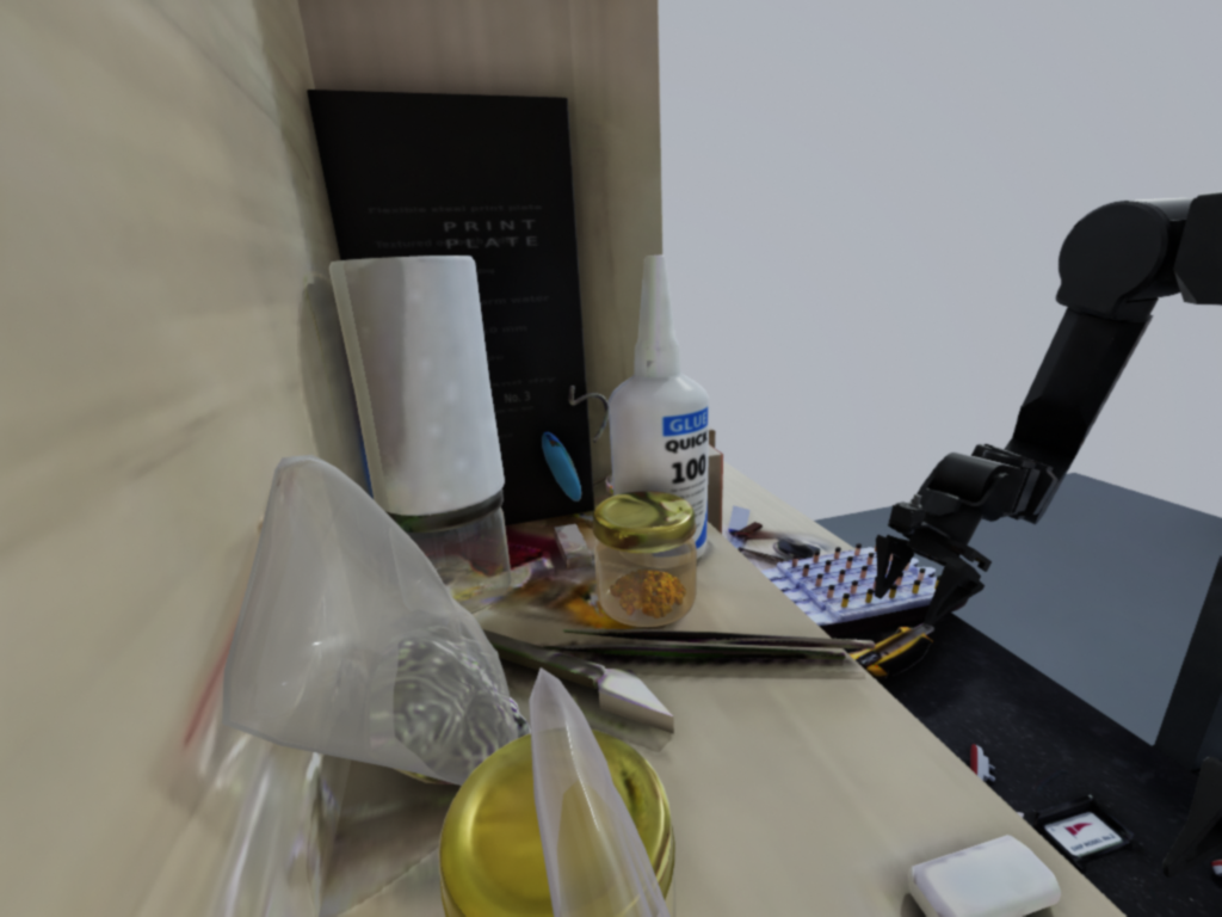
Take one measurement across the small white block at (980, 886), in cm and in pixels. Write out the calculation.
Physical size ≈ 3.2 cm
Edges: (920, 906), (1045, 865)
Apparent size = √((1045 - 920)² + (906 - 865)²) = 132 px
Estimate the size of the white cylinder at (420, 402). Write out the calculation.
Physical size ≈ 9.7 cm
Edges: (401, 256), (435, 514)
Apparent size = √((435 - 401)² + (514 - 256)²) = 260 px
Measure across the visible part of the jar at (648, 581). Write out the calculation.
Physical size ≈ 4.3 cm
Edges: (596, 584), (696, 580)
Apparent size = √((696 - 596)² + (584 - 580)²) = 100 px
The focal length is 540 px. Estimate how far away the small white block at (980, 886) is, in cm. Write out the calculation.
Depth = focal length · physical size / apparent size = 540 · 3.2 / 132 = 13.1 cm
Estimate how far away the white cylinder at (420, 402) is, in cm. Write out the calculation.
Depth = focal length · physical size / apparent size = 540 · 9.7 / 260 = 20.1 cm
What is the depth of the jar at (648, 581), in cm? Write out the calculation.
Depth = focal length · physical size / apparent size = 540 · 4.3 / 100 = 23.2 cm
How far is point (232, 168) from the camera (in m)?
0.141
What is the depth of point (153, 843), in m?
0.077
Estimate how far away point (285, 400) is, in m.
0.158
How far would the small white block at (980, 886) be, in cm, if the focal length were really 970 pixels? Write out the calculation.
Depth = focal length · physical size / apparent size = 970 · 3.2 / 132 = 23.5 cm
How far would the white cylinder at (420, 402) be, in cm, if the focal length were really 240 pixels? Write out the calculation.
Depth = focal length · physical size / apparent size = 240 · 9.7 / 260 = 9.0 cm
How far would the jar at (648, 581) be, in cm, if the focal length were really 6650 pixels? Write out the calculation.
Depth = focal length · physical size / apparent size = 6650 · 4.3 / 100 = 285.9 cm
